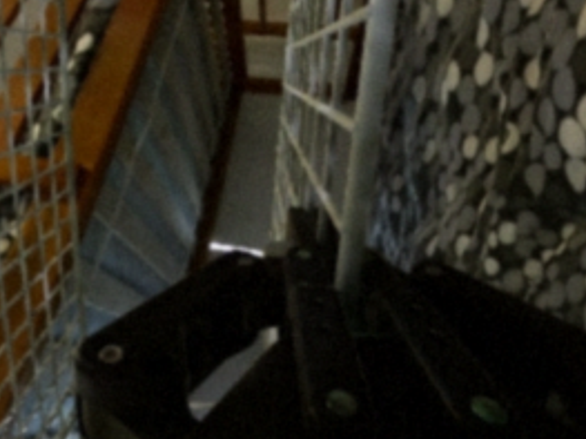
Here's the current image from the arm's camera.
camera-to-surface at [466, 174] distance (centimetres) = 79.5
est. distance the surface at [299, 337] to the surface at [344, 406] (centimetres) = 1.8
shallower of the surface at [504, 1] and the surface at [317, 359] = surface at [317, 359]
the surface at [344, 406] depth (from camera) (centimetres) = 7.4
